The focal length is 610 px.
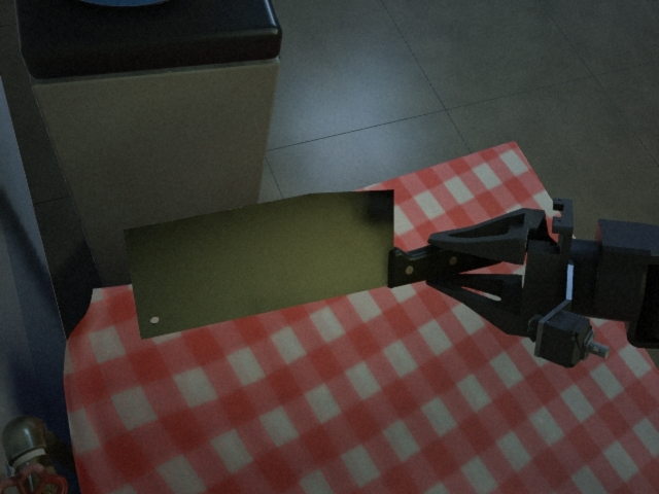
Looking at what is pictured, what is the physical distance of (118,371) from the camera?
0.624 metres

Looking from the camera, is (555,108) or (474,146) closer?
(474,146)

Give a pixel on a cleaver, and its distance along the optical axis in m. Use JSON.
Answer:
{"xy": [197, 258], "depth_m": 0.403}

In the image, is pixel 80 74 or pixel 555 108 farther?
pixel 555 108

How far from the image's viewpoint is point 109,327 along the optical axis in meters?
0.643

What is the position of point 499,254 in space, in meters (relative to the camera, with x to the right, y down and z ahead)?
(0.121, 0.005, 0.432)

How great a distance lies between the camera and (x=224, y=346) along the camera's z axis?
0.657 meters

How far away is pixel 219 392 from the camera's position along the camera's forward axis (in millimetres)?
634

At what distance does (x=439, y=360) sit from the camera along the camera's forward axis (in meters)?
0.695

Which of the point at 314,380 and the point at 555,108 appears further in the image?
the point at 555,108

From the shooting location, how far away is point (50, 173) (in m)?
1.533

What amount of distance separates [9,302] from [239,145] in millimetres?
379

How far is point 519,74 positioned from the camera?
6.602ft

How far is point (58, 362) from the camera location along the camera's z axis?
112.1 centimetres

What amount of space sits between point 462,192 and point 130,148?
1.467ft

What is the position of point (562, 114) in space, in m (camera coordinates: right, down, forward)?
(0.754, -0.428, 1.964)

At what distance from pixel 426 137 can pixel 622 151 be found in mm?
656

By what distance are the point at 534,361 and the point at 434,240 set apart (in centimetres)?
33.0
